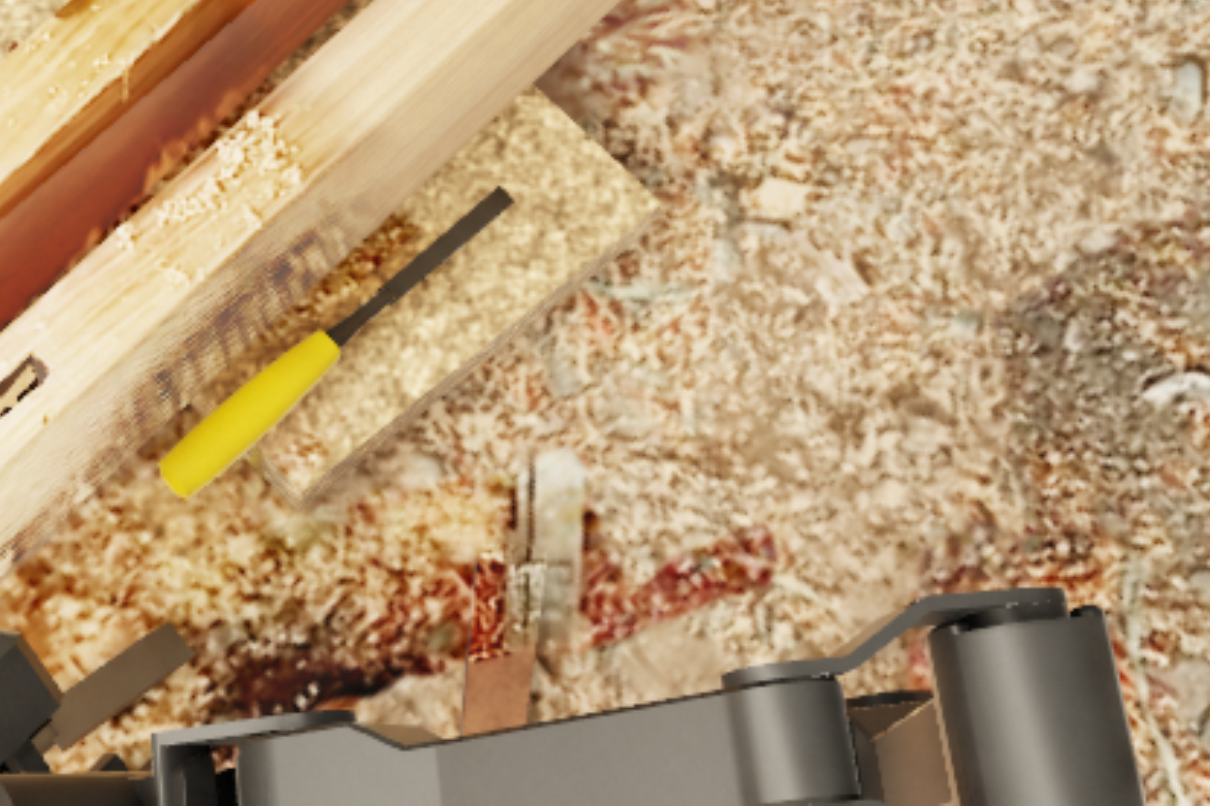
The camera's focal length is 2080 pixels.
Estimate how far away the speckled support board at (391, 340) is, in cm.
110.4
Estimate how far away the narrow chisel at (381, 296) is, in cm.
109.1
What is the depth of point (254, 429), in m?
1.012
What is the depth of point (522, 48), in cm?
103.2
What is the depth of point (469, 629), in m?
1.051
